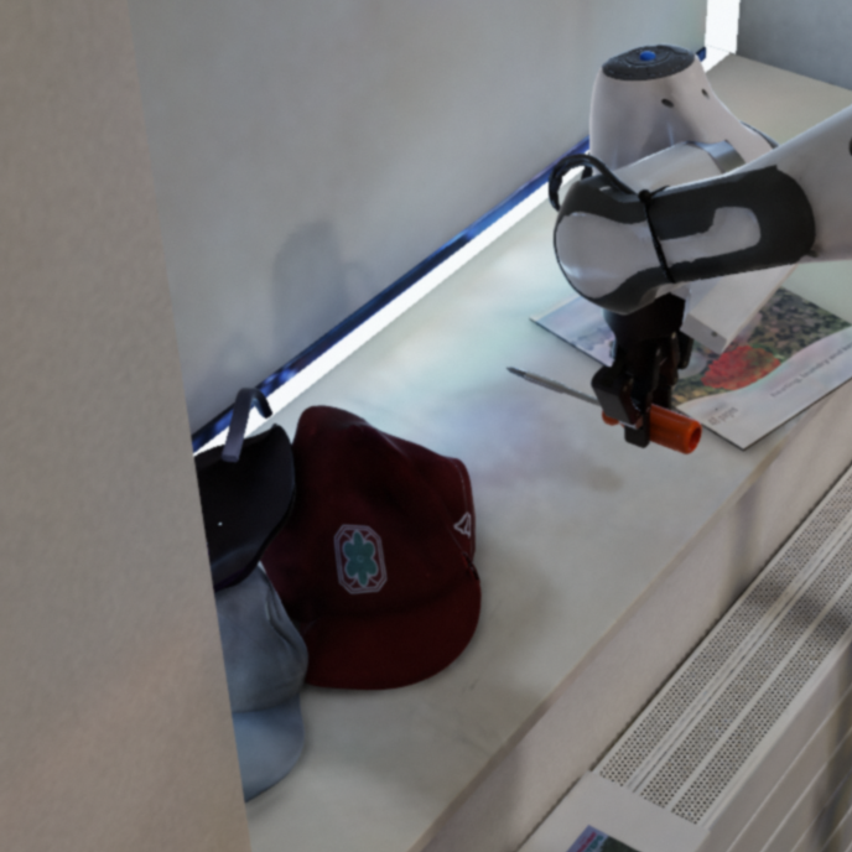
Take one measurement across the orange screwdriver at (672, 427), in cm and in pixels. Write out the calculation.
Physical size ≈ 3.0 cm
Endpoints: (666, 447), (678, 413)
Size in the image = √((678 - 666)² + (447 - 413)²) = 36 px
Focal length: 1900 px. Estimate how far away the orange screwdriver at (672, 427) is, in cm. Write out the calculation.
Depth = focal length × physical size / size in the image = 1900 × 3.0 / 36 = 158.3 cm
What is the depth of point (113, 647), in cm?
101.0
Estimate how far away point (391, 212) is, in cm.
179.8
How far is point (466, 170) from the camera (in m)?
1.879
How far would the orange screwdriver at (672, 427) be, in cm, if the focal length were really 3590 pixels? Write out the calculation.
Depth = focal length × physical size / size in the image = 3590 × 3.0 / 36 = 299.2 cm
